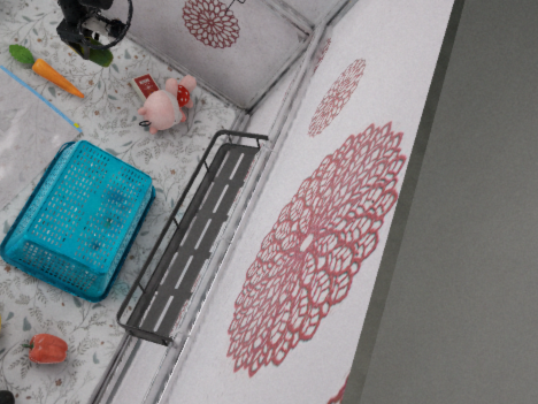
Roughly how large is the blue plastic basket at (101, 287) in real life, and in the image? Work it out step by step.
Actual span ≈ 33.0 cm
Opposite edges: (47, 282), (111, 155)
Span in the image = sqrt((111 - 47)^2 + (282 - 155)^2) = 142 px
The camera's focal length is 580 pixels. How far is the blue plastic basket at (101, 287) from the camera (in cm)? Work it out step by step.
Depth = focal length * actual span / span in the image = 580 * 33.0 / 142 = 134.8 cm
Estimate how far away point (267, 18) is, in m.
1.54
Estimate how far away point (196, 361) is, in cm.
92.3
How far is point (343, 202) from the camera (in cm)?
75.0
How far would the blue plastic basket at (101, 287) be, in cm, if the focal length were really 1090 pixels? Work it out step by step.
Depth = focal length * actual span / span in the image = 1090 * 33.0 / 142 = 253.3 cm
